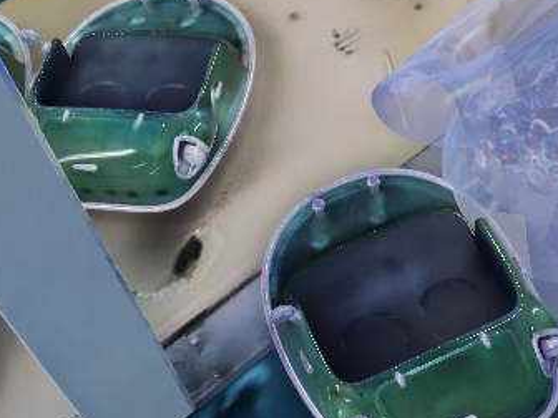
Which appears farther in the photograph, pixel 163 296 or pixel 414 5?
pixel 414 5

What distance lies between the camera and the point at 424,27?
0.733 meters

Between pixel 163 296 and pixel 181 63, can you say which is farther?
pixel 181 63

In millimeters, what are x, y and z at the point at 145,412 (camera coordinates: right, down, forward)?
(-69, 105, 575)

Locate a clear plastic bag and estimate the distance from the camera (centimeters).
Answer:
(515, 118), 55.8 centimeters

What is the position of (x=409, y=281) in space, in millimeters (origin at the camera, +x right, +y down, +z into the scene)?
(71, 39, 593)

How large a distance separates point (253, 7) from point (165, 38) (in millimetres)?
81

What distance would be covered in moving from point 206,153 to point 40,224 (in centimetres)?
21.4

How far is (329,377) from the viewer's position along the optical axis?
54.6 centimetres

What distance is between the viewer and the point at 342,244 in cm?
61.9

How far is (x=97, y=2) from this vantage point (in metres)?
0.804

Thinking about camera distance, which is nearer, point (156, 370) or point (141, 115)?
point (156, 370)

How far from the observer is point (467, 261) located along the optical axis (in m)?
0.594

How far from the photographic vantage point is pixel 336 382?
543mm

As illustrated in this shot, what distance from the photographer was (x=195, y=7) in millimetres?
741

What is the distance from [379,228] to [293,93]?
141 mm

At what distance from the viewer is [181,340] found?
24.72 inches

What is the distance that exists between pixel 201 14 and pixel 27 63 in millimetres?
121
